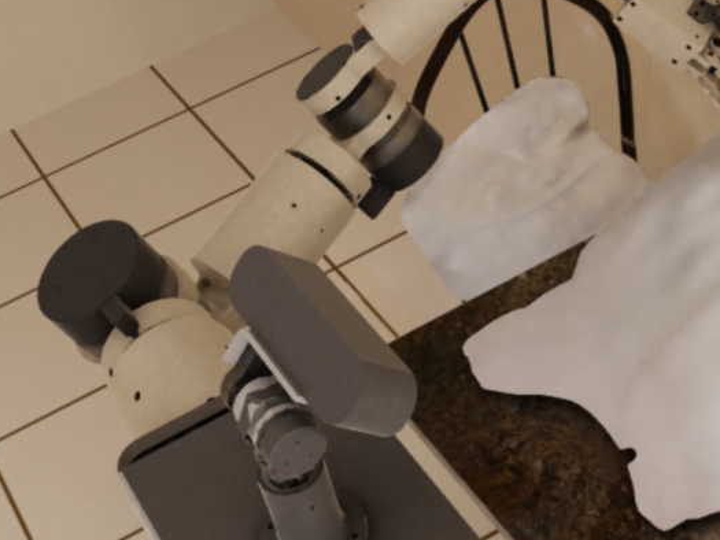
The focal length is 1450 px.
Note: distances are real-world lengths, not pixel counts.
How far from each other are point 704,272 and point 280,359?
73.9 centimetres

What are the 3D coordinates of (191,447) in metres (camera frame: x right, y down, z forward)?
(-0.120, 0.126, 1.028)

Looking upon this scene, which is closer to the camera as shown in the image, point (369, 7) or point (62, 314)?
point (62, 314)

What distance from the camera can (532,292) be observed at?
1.714 meters

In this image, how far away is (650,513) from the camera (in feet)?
4.679

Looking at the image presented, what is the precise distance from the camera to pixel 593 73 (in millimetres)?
2526

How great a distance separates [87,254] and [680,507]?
62.4 cm

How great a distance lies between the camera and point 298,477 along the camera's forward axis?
87.9cm

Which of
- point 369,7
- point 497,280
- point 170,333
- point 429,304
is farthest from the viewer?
point 429,304

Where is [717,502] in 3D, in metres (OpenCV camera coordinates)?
(0.347, 0.226, 1.402)

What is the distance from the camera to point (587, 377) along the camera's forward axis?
1536 mm

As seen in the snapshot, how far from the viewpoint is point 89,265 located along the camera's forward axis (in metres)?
1.264

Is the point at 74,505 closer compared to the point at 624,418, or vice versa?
the point at 624,418

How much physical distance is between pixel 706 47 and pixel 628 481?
44.2 cm

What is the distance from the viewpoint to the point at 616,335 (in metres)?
1.530

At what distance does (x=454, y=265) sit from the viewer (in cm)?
199.9

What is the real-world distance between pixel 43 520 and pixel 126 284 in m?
1.666

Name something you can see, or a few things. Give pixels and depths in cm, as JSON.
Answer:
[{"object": "black metal chair", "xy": [628, 129], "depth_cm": 217.3}]
